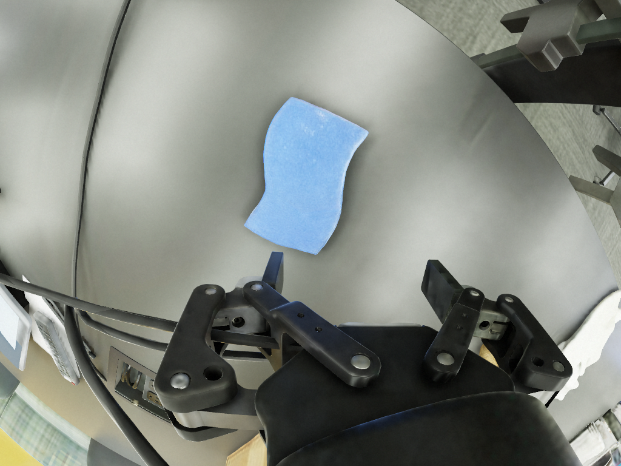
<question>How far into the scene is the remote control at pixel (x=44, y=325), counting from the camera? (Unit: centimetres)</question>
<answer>The range from the camera to the remote control at pixel (x=44, y=325) is 29.0 cm.</answer>
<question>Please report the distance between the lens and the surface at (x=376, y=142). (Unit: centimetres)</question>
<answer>Seen from the camera, the surface at (x=376, y=142) lies at a depth of 21.3 cm.</answer>
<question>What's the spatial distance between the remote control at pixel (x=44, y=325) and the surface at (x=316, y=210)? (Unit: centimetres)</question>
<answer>The actual distance between the remote control at pixel (x=44, y=325) and the surface at (x=316, y=210) is close to 48.6 cm.</answer>
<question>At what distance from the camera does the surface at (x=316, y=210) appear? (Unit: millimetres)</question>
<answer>The distance from the camera to the surface at (x=316, y=210) is 221 mm.</answer>
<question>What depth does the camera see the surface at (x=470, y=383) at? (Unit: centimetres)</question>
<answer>The distance from the camera to the surface at (x=470, y=383) is 6.6 cm.</answer>
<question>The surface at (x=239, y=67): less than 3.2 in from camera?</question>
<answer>Nope.</answer>
